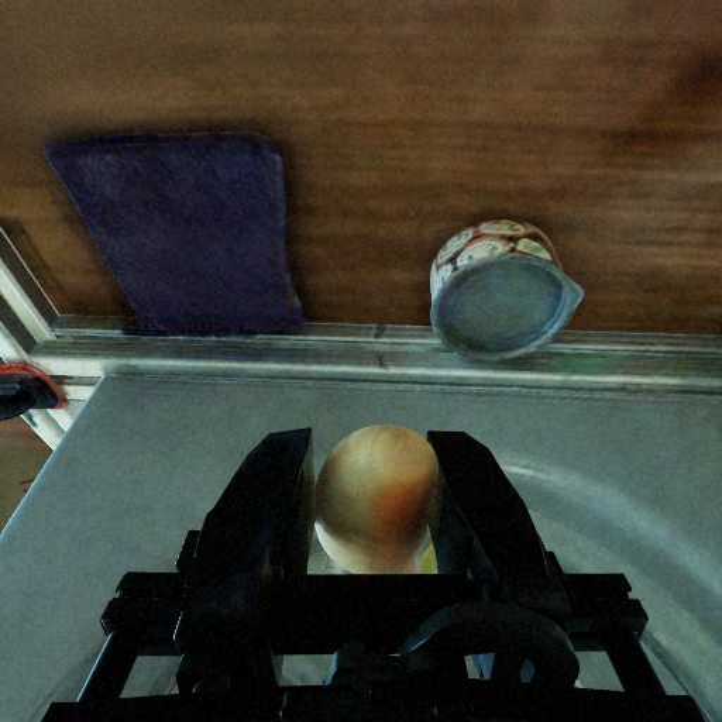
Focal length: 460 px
The range from the camera to the spot at (413, 157) is 0.203 meters.
A string stretched from the beige tapered cylinder at (378, 480) to the dark purple towel at (158, 195) would measure 0.179 meters.
distance from the spot at (336, 659) to the spot at (545, 643) is roughly 0.033 meters
Along the camera's viewing axis, the dark purple towel at (158, 195) is 0.212 meters out.
Seen from the camera, the beige tapered cylinder at (378, 480) lies at a depth of 0.102 meters.
The camera sees the spot at (336, 659) at a depth of 0.073 meters.
Relative to the camera, the spot at (690, 19) is deeper than the spot at (545, 643) by 0.090 meters.
